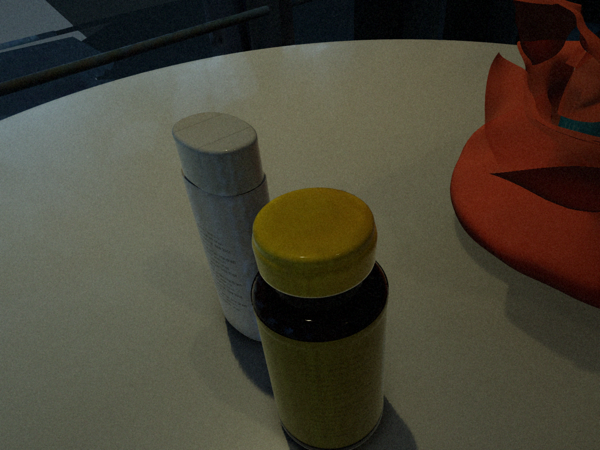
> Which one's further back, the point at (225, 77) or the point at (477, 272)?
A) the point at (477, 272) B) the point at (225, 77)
B
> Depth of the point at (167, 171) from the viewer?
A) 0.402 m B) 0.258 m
A
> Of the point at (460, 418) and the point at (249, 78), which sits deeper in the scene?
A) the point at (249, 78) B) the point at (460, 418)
A
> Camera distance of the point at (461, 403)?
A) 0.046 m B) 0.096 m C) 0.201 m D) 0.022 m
C
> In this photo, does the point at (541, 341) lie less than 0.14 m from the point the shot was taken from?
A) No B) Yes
A
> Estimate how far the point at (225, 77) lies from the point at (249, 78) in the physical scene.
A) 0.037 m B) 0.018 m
A
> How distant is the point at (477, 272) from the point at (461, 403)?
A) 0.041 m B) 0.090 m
B
